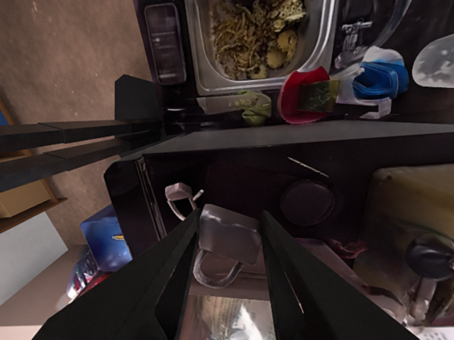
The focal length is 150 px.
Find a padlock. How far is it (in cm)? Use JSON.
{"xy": [243, 234], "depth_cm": 10.0}
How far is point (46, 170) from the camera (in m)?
0.437
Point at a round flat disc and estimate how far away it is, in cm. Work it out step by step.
Pixel: (313, 207)
Edges: (288, 220), (324, 184)
Size in the image = sqrt((324 - 288)^2 + (220 - 184)^2) = 51 px
Real size ≈ 6.7 cm
Distance from the camera = focal length * real size / size in the image = 150 * 6.7 / 51 = 19.7 cm
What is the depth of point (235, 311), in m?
0.198
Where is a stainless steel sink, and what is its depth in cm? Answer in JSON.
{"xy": [320, 52], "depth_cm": 39.6}
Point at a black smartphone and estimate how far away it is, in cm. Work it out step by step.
Pixel: (173, 69)
Edges: (151, 46), (182, 42)
Size in the image = sqrt((182 - 151)^2 + (46 - 42)^2) = 31 px
Real size ≈ 8.3 cm
Distance from the camera = focal length * real size / size in the image = 150 * 8.3 / 31 = 40.2 cm
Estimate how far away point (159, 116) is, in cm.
107.6
